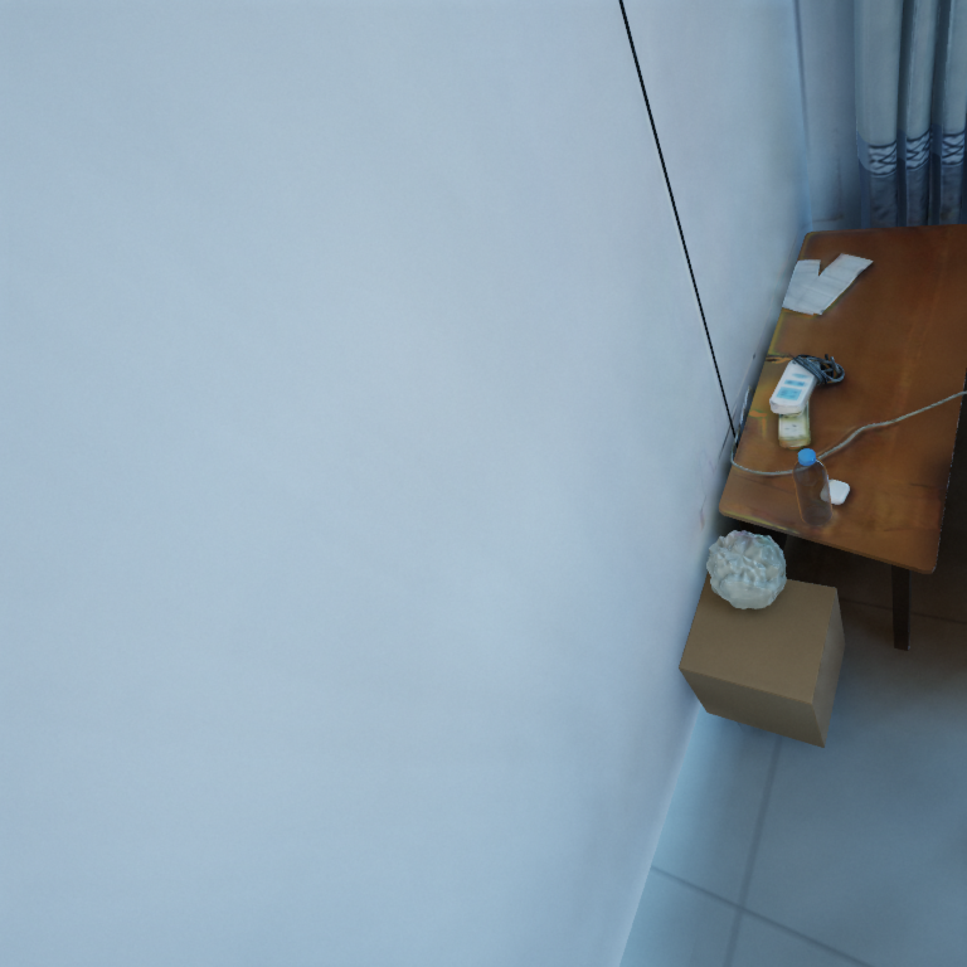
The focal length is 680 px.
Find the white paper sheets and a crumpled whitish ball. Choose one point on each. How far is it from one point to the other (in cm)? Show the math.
White paper sheets: pixel (820, 288), depth: about 176.6 cm
Crumpled whitish ball: pixel (747, 555), depth: about 149.6 cm
Offset across the image: about 72.7 cm
Depth offset = 176.6 - 149.6 = 27.0 cm
Distance = sqrt(offset across the image^2 + depth offset^2) = sqrt(72.7^2 + 27.0^2) = 77.6 cm
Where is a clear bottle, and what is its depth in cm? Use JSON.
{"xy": [812, 497], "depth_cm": 133.1}
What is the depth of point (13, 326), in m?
0.432
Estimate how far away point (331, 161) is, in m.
0.612
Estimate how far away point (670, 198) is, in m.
1.211
